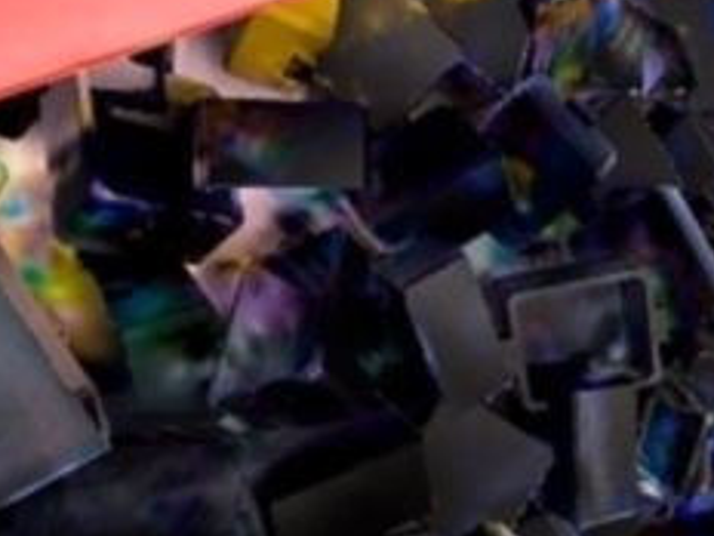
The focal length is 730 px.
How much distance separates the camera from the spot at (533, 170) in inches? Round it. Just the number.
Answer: 8
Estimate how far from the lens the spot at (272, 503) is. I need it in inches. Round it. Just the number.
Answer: 6
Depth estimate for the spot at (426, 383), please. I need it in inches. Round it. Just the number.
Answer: 7
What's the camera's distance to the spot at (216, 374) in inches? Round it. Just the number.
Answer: 7
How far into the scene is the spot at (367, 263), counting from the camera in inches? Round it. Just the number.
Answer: 7
